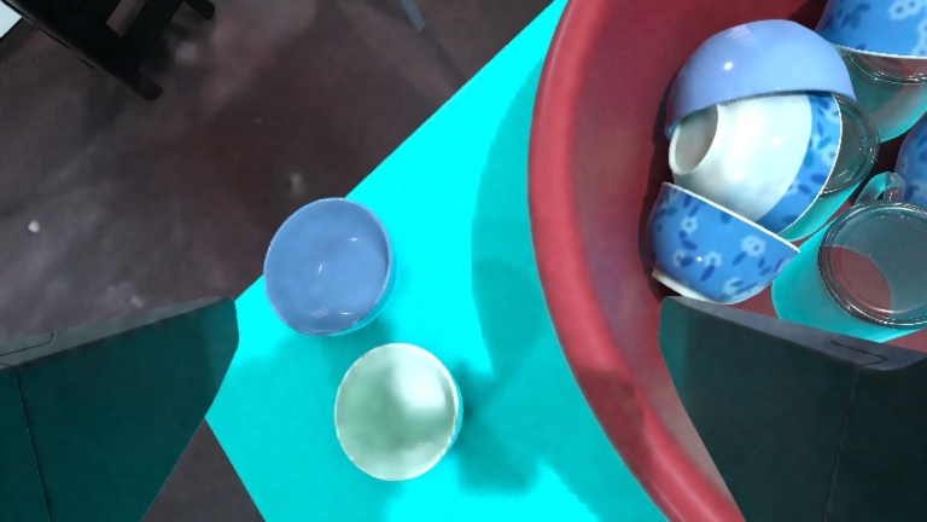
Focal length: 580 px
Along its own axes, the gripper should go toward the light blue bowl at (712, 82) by 5.2 inches to the right and 2.0 inches up.
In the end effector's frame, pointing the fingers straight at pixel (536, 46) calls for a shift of 2.3 inches to the right and 3.1 inches up.
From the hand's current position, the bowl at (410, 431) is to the left.
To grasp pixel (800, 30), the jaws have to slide right.
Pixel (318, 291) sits 13.2 inches from the gripper's fingertips.
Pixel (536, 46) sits 14.7 inches from the gripper's fingertips.
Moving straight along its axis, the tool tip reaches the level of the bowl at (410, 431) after 9.1 inches.
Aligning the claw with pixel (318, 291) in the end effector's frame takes 4.2 inches to the left and 3.9 inches down.
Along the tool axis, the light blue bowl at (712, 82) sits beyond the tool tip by 8.0 inches.
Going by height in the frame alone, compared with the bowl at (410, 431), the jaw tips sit higher.
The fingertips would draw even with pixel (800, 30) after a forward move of 8.2 inches.
